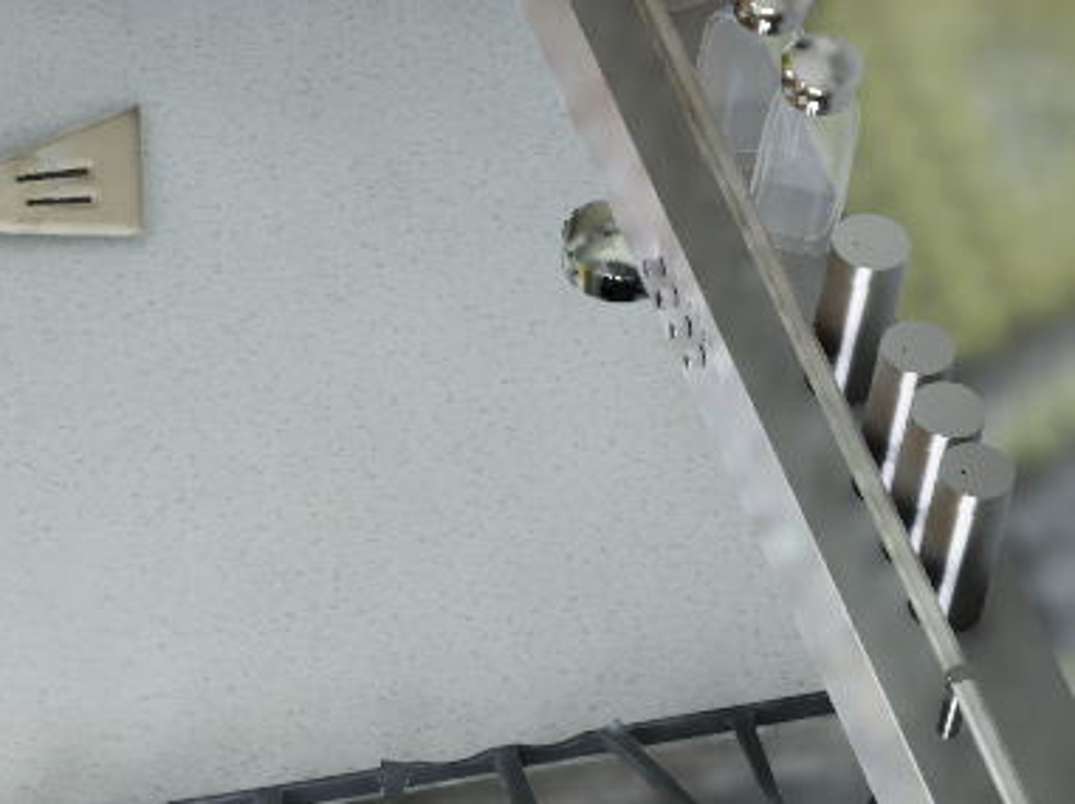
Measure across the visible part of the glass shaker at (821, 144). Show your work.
Physical span ≈ 3.9 cm
Edge pixels: (762, 132), (854, 151)
Span in the image = √((854 − 762)² + (151 − 132)²) = 94 px
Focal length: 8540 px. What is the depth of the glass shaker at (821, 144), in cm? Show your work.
Depth = focal length × physical span ÷ span in the image = 8540 × 3.9 ÷ 94 = 354.3 cm
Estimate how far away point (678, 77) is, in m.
3.60
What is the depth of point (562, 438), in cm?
462.1
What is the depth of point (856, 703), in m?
3.46
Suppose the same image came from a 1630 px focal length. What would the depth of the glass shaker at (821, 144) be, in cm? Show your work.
Depth = focal length × physical span ÷ span in the image = 1630 × 3.9 ÷ 94 = 67.6 cm
